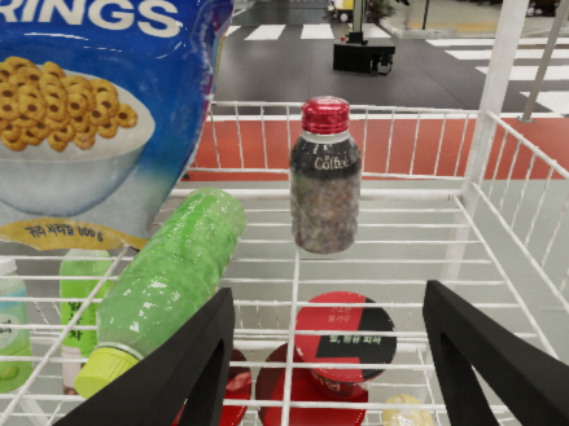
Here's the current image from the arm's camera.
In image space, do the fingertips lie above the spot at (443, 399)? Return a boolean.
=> true
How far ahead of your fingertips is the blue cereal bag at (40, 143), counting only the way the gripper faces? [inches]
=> 7 in
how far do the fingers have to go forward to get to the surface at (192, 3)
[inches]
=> 8 in
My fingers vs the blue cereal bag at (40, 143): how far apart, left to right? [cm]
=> left by 22 cm
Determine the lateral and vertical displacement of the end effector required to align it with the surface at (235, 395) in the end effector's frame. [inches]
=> left by 3 in; down by 12 in
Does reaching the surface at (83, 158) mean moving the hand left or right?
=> left
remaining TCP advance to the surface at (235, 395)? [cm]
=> 17 cm
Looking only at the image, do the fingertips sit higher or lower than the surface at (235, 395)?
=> higher
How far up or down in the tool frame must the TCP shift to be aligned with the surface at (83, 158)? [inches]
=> down by 1 in
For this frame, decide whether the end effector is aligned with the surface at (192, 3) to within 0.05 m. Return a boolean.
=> false
